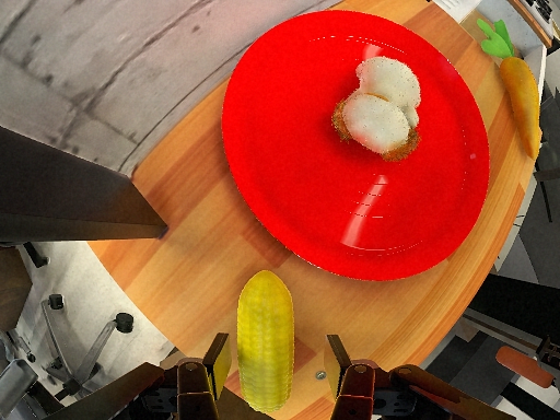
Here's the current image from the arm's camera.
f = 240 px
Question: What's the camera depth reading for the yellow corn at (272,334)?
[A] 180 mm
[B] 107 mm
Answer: B

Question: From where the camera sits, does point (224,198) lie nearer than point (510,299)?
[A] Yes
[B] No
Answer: A

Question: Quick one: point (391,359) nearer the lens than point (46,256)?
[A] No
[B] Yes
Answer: B

